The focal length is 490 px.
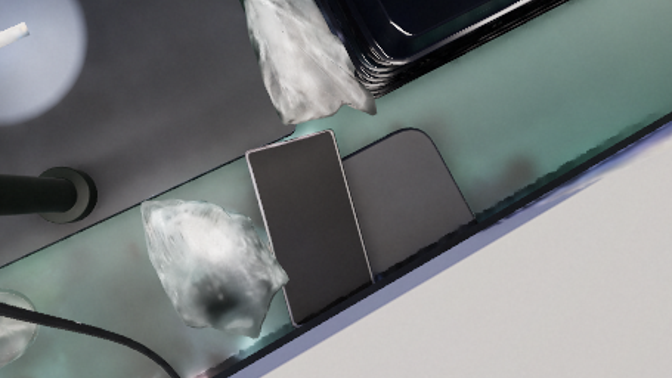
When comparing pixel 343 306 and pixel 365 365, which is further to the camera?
pixel 343 306

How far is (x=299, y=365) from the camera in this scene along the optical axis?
318 millimetres

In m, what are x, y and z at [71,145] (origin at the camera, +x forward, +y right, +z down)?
(0.417, -0.230, -0.038)

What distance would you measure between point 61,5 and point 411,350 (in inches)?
15.89

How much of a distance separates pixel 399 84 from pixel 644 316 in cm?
31.3

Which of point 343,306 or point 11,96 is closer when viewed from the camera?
point 343,306

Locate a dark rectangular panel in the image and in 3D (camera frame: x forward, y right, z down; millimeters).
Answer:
[322,232], at (431, -12, 39)

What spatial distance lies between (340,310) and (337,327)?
1.26 inches

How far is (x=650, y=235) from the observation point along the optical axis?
9.77 inches

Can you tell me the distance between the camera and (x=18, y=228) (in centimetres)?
41.1

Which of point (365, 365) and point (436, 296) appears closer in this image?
point (365, 365)

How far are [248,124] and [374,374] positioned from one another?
0.834 ft

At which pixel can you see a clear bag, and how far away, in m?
(194, 256), 0.389 m

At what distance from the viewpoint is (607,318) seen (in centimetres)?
20.2

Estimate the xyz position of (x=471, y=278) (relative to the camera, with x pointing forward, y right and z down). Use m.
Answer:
(0.310, 0.085, 0.056)

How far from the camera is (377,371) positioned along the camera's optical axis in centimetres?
25.8

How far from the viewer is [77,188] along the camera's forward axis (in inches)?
15.74

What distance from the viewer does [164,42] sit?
0.426 metres

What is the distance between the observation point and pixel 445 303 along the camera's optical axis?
29.4 centimetres
